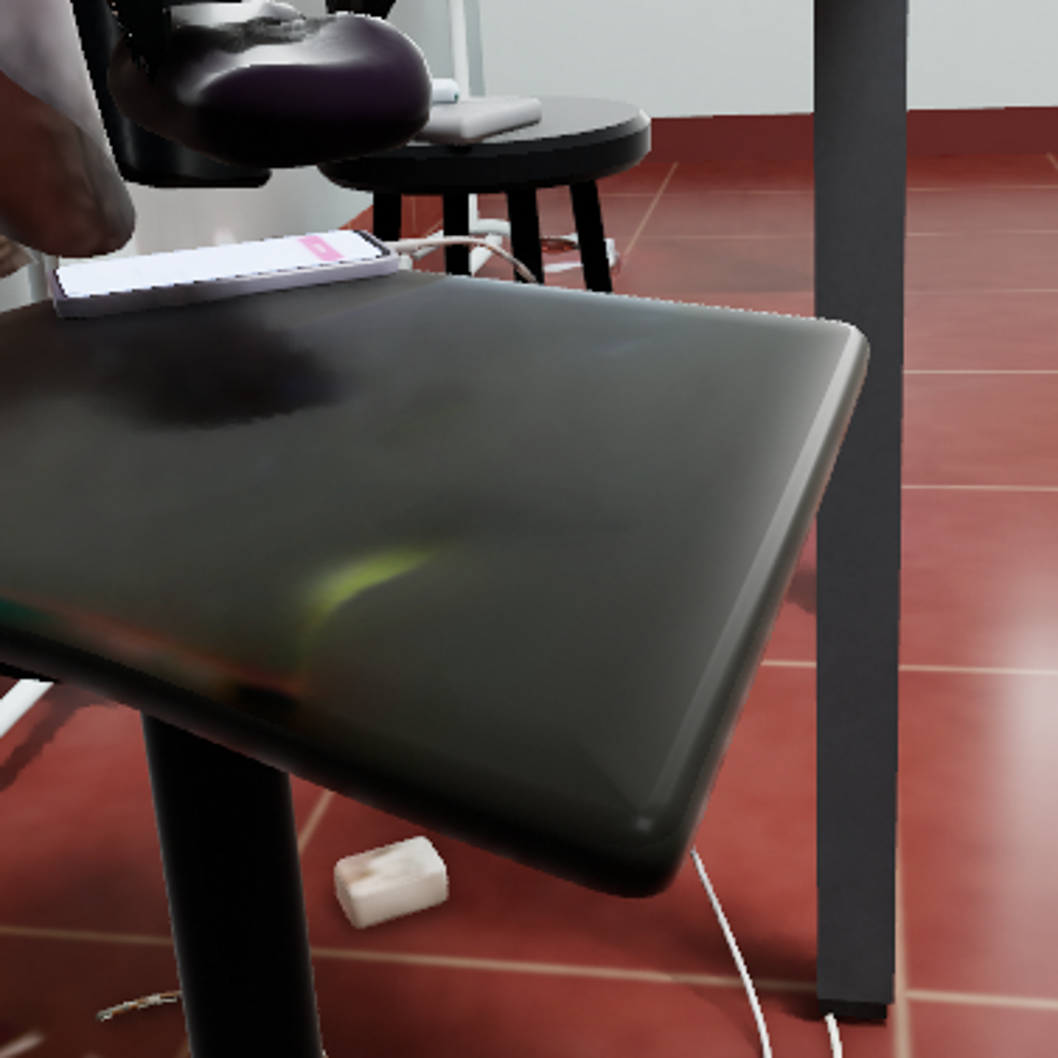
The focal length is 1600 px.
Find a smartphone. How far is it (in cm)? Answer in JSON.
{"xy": [209, 276], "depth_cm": 75.0}
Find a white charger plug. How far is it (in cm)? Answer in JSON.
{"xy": [371, 893], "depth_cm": 99.3}
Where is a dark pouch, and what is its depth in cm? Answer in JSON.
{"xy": [366, 94], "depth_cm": 53.1}
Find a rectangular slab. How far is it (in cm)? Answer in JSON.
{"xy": [498, 122], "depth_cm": 109.3}
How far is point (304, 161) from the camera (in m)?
0.54
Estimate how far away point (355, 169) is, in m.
1.11
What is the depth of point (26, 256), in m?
1.04
